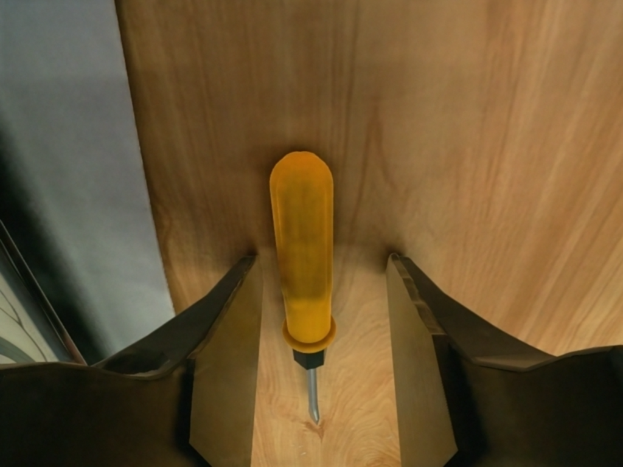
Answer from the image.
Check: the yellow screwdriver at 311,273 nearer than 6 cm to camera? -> nope
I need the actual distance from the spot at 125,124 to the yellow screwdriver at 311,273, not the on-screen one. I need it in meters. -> Best guess: 0.063 m.
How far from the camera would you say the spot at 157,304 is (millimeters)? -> Looks like 151 mm.
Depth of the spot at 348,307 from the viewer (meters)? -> It's 0.166 m away.
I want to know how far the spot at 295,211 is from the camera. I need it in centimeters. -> 11.2 cm.
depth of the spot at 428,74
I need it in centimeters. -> It's 10.4 cm away.
